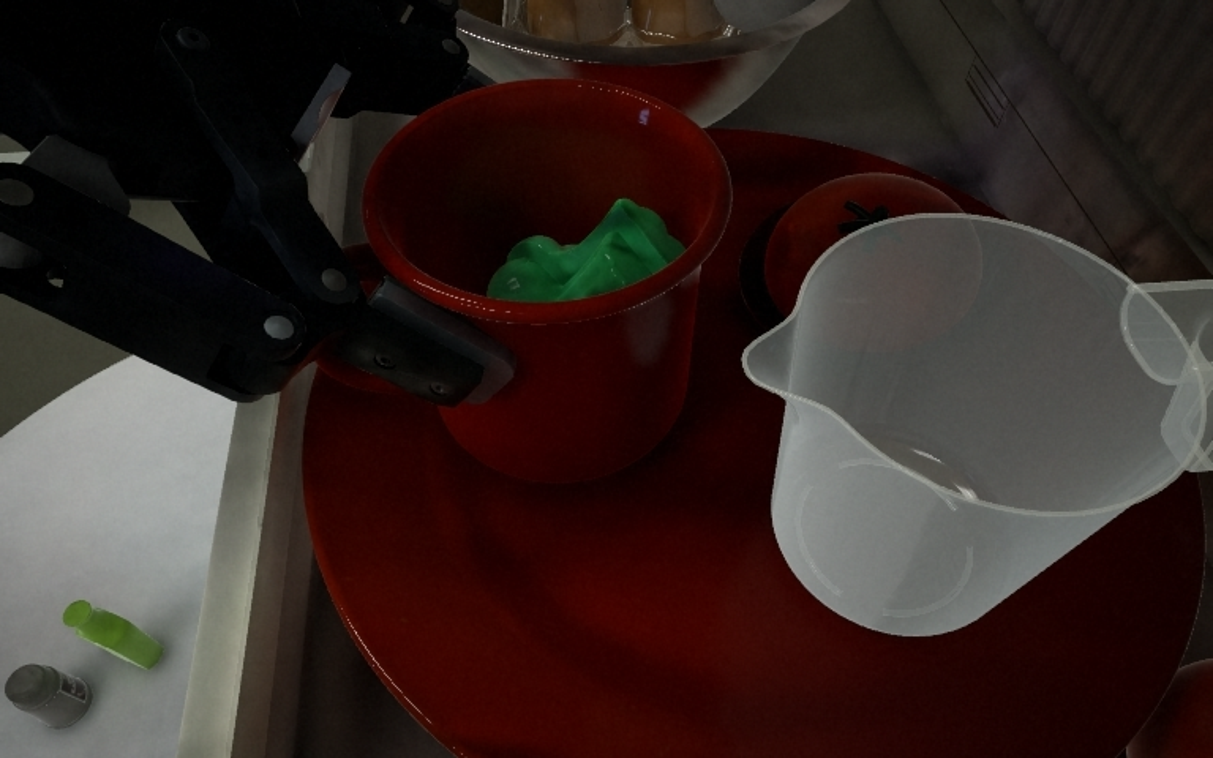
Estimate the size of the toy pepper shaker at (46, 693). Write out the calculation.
Actual span ≈ 7.6 cm
Edges: (10, 675), (85, 713)
Span in pixels = √((85 − 10)² + (713 − 675)²) = 84 px
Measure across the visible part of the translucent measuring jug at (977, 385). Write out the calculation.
Actual span ≈ 9.7 cm
Edges: (977, 214), (977, 618)
Span in pixels = 618 − 214 = 404 px
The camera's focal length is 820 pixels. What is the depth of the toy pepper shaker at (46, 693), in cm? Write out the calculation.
Depth = focal length × actual span / span in pixels = 820 × 7.6 / 84 = 74.2 cm
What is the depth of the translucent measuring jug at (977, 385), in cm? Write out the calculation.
Depth = focal length × actual span / span in pixels = 820 × 9.7 / 404 = 19.7 cm
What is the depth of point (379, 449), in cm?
24.4
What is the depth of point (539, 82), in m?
0.229
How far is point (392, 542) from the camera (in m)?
0.224
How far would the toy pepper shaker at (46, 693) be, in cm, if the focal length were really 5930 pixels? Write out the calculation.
Depth = focal length × actual span / span in pixels = 5930 × 7.6 / 84 = 536.5 cm
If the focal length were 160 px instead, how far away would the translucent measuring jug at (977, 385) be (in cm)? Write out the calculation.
Depth = focal length × actual span / span in pixels = 160 × 9.7 / 404 = 3.8 cm
